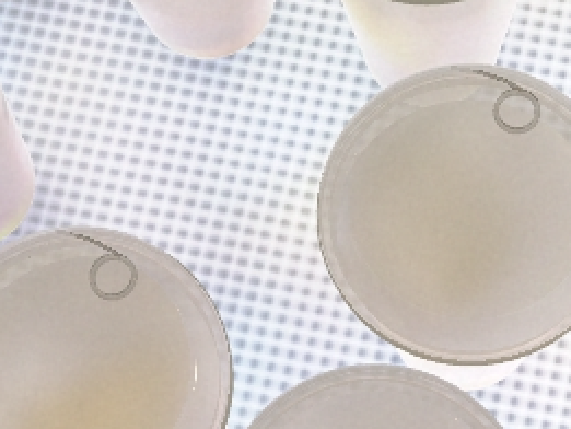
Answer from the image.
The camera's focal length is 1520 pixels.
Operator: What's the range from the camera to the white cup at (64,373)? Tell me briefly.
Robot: Somewhere near 43.6 cm.
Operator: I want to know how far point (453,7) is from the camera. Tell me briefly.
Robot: 49.9 cm from the camera.
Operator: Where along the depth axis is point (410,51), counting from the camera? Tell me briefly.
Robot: That's 54.6 cm.
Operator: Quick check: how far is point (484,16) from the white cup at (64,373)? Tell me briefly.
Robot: Roughly 19.2 cm in a straight line.
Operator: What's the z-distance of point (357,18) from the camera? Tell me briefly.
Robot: Around 54.3 cm.
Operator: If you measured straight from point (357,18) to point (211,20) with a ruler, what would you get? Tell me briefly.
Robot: I get 7.0 cm.
